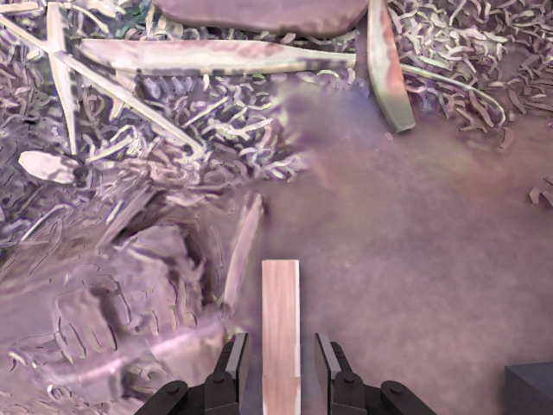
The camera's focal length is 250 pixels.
Need depth of the curved wood offcut near (383, 74) from the camera. A rough figure will do.

8 in

does the gripper need to shift left to line up with the pale wood offcut near (241, 51)
Yes or no?

yes

how should u move the fingers to reach the spot at pixel (4, 185) (side, height, depth)
A rough figure will do.

12 in to the left / 4 in up / 5 in forward

Compute the distance from the fingertips to the spot at pixel (245, 68). A rough figure will do.

9 in

